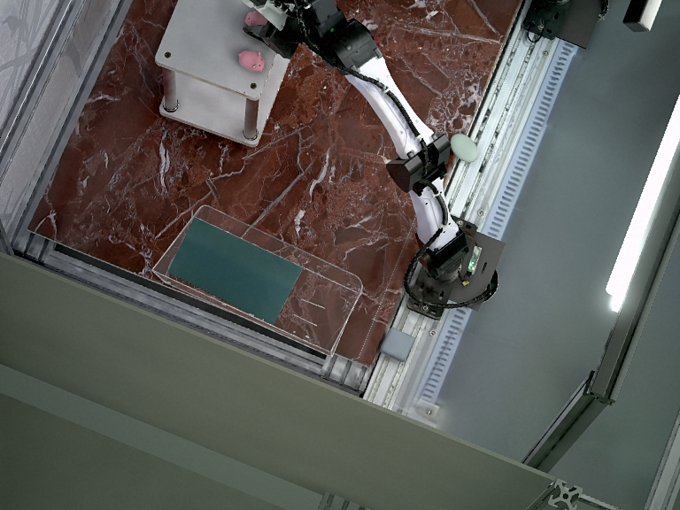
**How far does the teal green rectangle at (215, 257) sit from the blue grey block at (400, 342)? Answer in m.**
0.48 meters or so.

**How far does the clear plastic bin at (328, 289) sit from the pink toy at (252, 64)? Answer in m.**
0.42 meters or so.

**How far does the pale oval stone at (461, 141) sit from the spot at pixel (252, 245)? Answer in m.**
0.61 meters or so.

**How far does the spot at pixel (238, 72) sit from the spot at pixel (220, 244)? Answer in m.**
0.32 meters or so.

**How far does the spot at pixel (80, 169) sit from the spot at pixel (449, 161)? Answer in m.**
0.71 meters or so.

